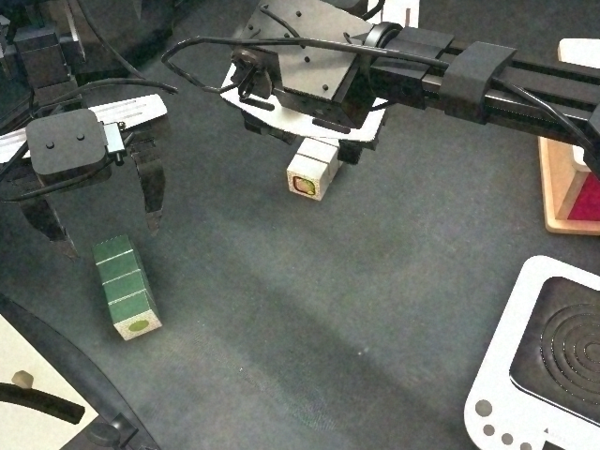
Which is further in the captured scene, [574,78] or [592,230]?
[592,230]

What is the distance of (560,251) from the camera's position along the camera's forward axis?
62.0 centimetres

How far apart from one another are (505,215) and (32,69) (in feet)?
1.455

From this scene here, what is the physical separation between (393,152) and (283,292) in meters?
0.198

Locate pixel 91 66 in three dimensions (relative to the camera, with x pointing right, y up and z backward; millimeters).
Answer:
(-241, 183, -757)

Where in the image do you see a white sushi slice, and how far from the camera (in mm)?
(331, 152), 657 mm

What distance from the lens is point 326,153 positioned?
65.7cm

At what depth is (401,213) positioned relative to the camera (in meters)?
0.657

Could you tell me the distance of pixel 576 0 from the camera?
2.626ft

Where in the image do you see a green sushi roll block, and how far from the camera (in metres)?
[114, 250], 0.614 metres

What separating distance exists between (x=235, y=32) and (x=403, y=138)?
0.297m

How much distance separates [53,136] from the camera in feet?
1.438

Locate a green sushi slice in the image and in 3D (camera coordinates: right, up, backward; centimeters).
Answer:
(115,286), at (-16.7, -5.6, -59.3)

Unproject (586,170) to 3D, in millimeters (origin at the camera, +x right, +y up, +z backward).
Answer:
(237, 45, -544)

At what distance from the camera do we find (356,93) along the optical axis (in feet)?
1.337

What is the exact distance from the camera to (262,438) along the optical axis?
549mm

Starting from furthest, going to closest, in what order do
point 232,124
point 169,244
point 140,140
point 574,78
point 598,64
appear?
point 232,124 → point 169,244 → point 598,64 → point 140,140 → point 574,78

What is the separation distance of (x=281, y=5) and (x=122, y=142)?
142 millimetres

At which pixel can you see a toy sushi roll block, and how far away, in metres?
(299, 177), 0.652 metres

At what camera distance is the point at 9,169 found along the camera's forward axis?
1.449ft

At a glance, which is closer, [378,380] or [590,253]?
[378,380]
